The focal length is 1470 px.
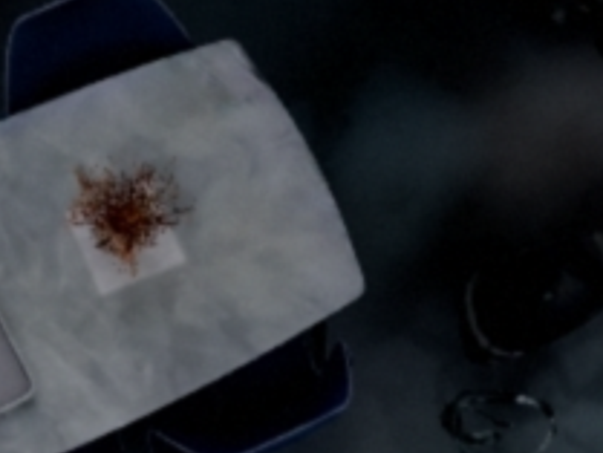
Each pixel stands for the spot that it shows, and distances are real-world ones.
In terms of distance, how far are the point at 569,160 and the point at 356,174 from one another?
0.572m

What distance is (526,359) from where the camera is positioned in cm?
382.9

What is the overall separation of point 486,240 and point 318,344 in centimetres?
61.6

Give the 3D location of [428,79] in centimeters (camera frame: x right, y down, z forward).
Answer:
(33.8, -39.4, 401.5)

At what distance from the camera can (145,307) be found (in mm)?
3004

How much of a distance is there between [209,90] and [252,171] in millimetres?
202

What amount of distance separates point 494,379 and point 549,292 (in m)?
0.263

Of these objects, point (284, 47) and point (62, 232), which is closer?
point (62, 232)

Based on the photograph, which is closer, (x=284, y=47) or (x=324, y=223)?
(x=324, y=223)

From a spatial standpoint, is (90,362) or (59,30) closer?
(90,362)

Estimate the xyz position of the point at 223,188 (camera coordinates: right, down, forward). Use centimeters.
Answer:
(-16.3, -7.9, 309.6)

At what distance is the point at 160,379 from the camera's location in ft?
9.730

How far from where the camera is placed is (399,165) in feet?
12.913

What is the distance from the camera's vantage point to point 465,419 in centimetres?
376.5

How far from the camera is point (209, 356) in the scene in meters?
2.992

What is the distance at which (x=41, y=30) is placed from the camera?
10.254 ft

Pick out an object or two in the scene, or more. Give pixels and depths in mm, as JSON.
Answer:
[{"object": "red brown dried twigs", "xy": [116, 217], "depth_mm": 2930}]

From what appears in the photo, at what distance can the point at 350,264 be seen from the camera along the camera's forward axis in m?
3.084
